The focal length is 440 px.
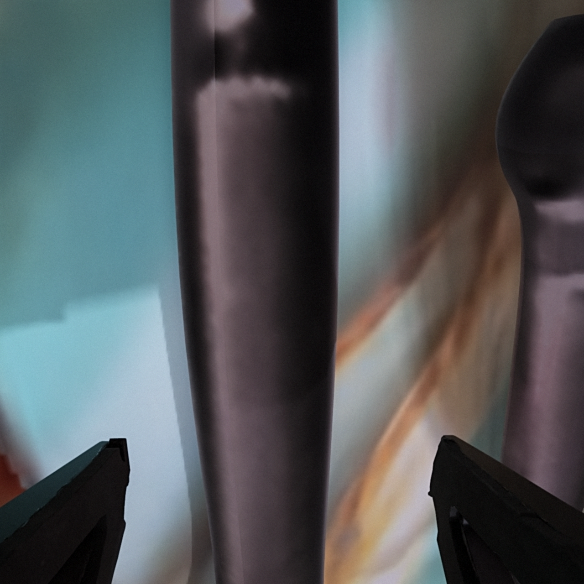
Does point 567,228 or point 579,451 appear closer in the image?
point 567,228

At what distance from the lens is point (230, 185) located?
9.4cm

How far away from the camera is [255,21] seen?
86mm

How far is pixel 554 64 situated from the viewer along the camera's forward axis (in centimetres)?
11.7

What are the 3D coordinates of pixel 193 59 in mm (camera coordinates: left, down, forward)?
(20, -48, 91)

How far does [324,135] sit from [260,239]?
0.03 meters

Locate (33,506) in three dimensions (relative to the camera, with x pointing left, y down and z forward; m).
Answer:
(0.037, 0.031, 0.063)

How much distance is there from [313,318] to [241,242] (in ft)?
0.09

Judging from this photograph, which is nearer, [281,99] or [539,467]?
[281,99]

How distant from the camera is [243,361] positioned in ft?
0.35

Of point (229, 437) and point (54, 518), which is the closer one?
point (54, 518)

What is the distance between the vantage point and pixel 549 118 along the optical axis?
11.9 centimetres

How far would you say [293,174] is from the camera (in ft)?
0.31

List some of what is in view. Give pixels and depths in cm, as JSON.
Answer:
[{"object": "microphone", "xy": [280, 224], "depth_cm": 9.7}]

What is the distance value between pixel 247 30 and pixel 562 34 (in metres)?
0.09

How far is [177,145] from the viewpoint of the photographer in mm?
102

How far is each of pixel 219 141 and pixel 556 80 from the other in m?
0.09

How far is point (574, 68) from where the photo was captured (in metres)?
0.11
